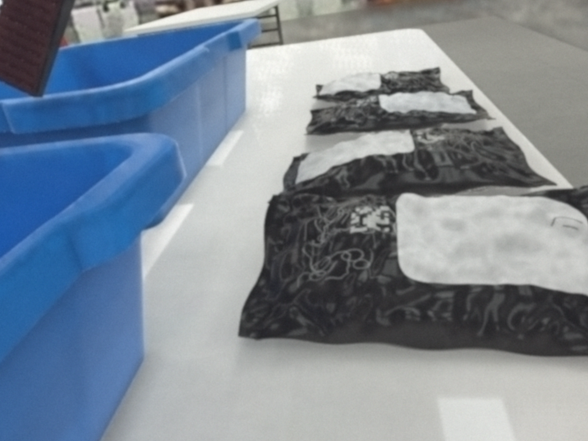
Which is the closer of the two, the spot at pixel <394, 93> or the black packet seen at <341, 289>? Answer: black packet seen at <341, 289>
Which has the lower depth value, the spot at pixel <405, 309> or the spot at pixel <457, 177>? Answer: spot at pixel <405, 309>
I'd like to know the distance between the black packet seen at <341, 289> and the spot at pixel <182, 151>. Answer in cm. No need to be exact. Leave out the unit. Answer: 17
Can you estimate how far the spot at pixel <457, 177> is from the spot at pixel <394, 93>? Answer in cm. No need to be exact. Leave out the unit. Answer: 22
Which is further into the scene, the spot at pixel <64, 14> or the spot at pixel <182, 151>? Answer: spot at pixel <182, 151>
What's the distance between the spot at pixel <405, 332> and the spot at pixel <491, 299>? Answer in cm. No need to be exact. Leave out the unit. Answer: 3
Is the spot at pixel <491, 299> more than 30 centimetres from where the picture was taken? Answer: Nope
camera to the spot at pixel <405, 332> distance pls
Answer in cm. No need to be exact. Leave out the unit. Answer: 16
